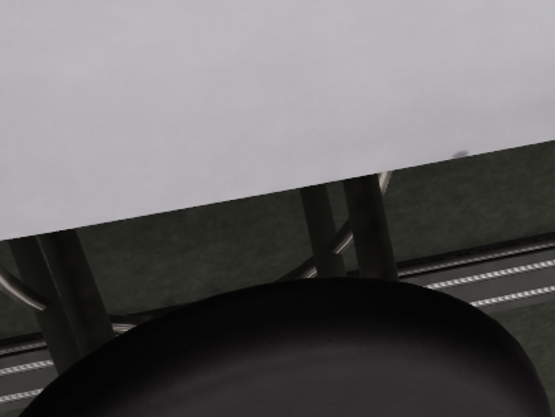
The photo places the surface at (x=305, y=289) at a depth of 74.3 cm.
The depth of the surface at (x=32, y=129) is 33.7 cm.
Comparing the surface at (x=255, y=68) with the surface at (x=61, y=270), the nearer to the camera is the surface at (x=255, y=68).
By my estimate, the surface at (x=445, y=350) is 75.2 cm from the camera.
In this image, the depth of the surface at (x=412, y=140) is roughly 37.0 cm.
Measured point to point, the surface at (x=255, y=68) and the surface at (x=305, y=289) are 40.9 cm apart.
